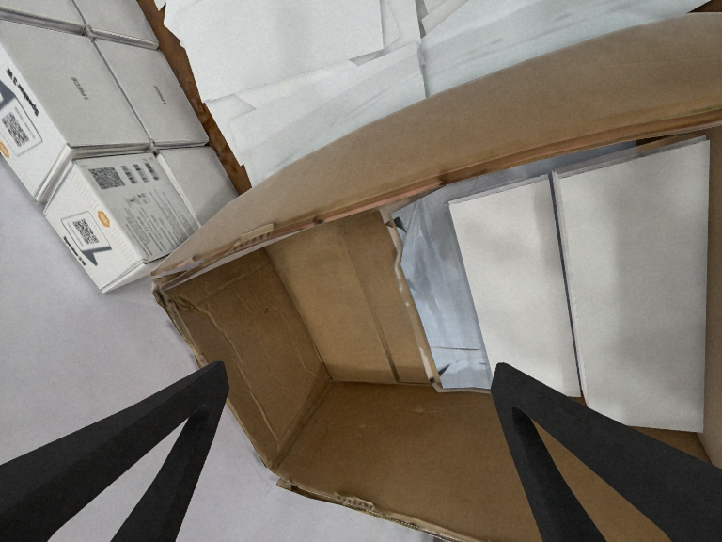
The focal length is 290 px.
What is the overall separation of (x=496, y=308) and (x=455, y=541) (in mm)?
260

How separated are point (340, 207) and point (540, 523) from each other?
0.16 meters

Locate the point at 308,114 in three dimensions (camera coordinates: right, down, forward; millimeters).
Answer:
(-61, -184, 337)

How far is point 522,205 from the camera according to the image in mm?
279

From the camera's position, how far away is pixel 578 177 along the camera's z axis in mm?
220

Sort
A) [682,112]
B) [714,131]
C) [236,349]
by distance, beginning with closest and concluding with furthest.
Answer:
1. [682,112]
2. [714,131]
3. [236,349]

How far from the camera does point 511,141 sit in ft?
0.42

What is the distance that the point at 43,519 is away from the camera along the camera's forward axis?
1.84 inches

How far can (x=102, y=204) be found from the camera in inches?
12.75

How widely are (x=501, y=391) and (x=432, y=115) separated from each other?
189 mm

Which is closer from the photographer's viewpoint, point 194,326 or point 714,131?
point 714,131

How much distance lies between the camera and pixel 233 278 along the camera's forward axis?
41.5 cm

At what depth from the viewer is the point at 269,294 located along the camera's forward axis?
1.555 ft

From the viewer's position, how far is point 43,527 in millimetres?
47

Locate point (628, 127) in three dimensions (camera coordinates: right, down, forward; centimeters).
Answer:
(10.2, -5.5, 10.9)

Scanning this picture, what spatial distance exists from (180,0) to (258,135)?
179mm

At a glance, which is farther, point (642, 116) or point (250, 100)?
point (250, 100)
